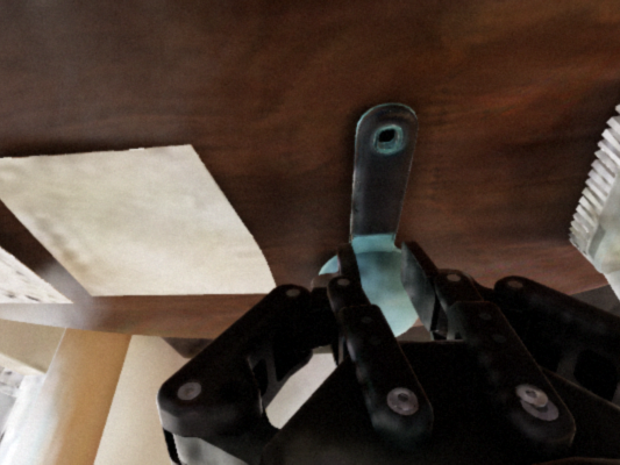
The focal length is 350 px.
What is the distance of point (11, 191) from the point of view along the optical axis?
14.7 centimetres

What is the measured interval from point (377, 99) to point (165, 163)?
0.285ft

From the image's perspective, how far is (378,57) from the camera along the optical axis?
112mm

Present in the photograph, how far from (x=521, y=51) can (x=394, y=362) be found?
0.344ft

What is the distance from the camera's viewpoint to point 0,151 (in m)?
0.138

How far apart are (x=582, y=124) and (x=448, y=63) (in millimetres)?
64

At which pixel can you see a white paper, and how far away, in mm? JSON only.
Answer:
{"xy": [176, 202], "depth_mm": 161}

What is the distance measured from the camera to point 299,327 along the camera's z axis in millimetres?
116

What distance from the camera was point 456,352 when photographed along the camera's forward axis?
0.297 ft

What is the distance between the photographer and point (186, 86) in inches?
4.66

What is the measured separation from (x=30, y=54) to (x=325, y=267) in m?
0.153

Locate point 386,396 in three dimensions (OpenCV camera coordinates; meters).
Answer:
(0.015, 0.033, 0.070)

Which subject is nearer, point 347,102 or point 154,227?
point 347,102

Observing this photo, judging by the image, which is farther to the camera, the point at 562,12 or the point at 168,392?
the point at 562,12

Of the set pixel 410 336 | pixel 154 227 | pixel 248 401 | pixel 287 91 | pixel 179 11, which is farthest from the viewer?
pixel 410 336

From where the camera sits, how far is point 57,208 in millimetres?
160

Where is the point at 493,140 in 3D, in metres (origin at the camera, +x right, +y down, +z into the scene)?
(0.073, -0.037, 0.139)

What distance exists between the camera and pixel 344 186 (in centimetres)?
15.7
